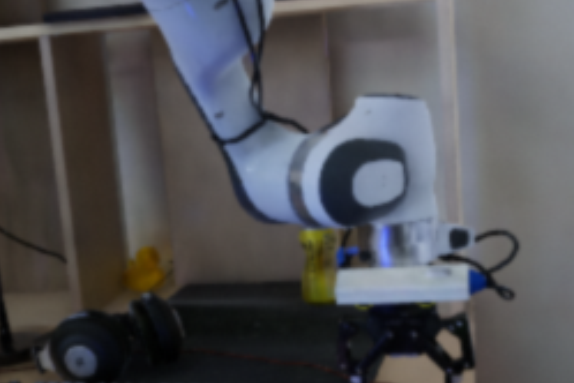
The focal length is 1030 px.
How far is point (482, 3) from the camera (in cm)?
167.7
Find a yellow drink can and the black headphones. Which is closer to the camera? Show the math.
Yellow drink can: at (316, 254), depth ≈ 158.2 cm
Black headphones: at (77, 340), depth ≈ 133.1 cm
Depths: 133.1 < 158.2
Closer: black headphones
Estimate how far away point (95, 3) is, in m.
1.816
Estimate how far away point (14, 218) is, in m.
1.889
